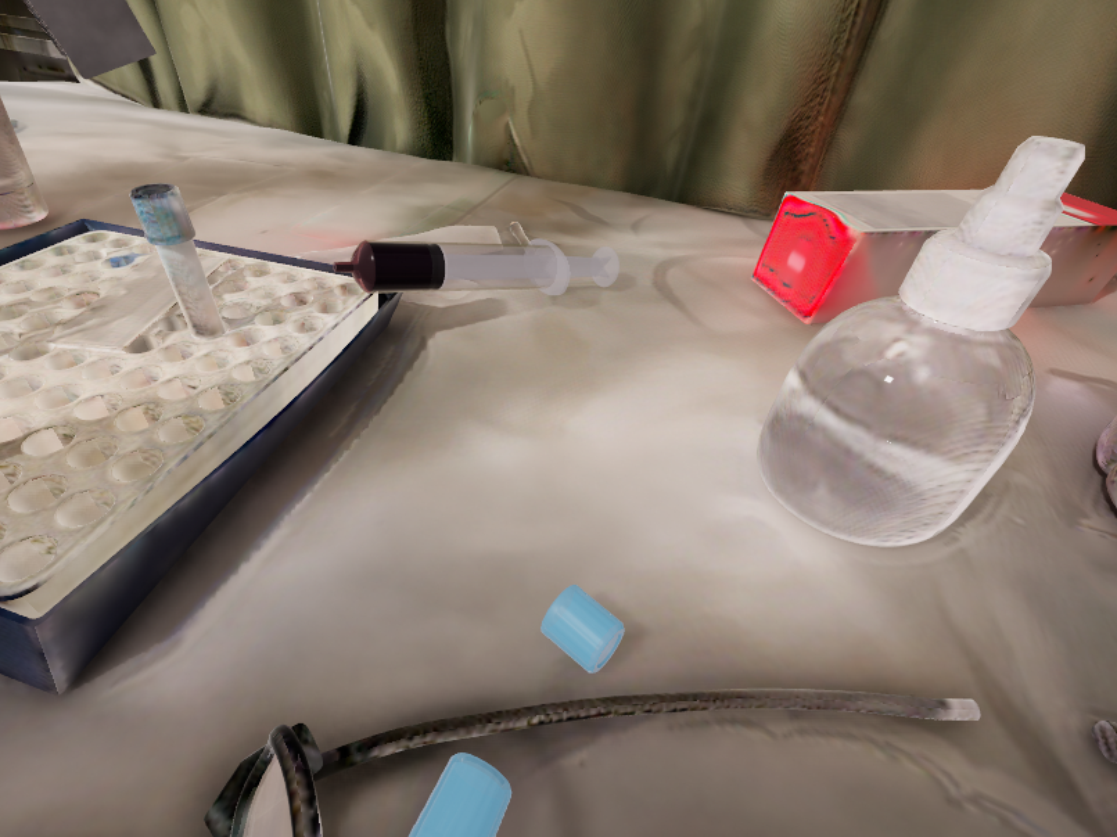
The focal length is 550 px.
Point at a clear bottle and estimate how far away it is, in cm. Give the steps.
Location: (848, 424)
Opposite edges: (838, 537), (945, 324)
Size in pixels = √((945 - 838)² + (537 - 324)²) = 238 px
True size ≈ 6.9 cm
Depth = focal length × true size / size in pixels = 550 × 6.9 / 238 = 15.9 cm
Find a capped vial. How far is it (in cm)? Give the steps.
Location: (198, 319)
Opposite edges: (174, 245), (209, 339)
Size in pixels = √((209 - 174)² + (339 - 245)²) = 100 px
True size ≈ 3.6 cm
Depth = focal length × true size / size in pixels = 550 × 3.6 / 100 = 19.8 cm
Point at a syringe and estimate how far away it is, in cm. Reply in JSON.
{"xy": [374, 275], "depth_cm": 22.1}
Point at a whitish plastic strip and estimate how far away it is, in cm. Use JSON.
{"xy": [94, 324], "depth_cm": 20.4}
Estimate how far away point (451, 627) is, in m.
0.145
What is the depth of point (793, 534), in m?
0.177
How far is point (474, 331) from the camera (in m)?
0.263
